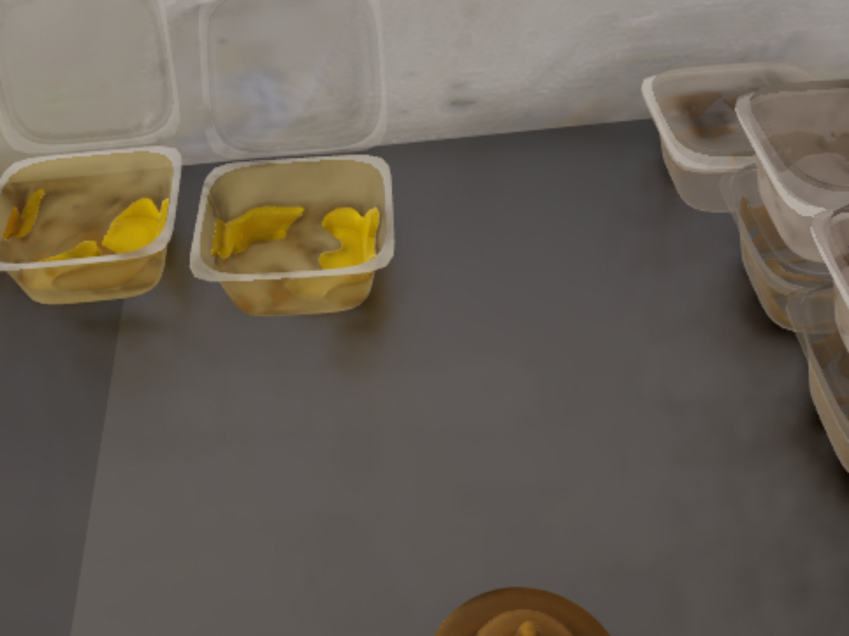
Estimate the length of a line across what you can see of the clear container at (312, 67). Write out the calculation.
Real span ≈ 12.7 cm
Opposite edges: (202, 74), (384, 63)
Apparent span = √((384 − 202)² + (74 − 63)²) = 182 px
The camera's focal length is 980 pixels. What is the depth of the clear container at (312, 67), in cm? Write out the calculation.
Distance = focal length × real span / apparent span = 980 × 12.7 / 182 = 68.4 cm
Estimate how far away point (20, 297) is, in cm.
65.6
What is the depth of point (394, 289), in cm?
64.1
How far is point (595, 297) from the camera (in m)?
0.623
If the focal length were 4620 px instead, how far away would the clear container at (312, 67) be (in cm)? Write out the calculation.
Distance = focal length × real span / apparent span = 4620 × 12.7 / 182 = 322.4 cm
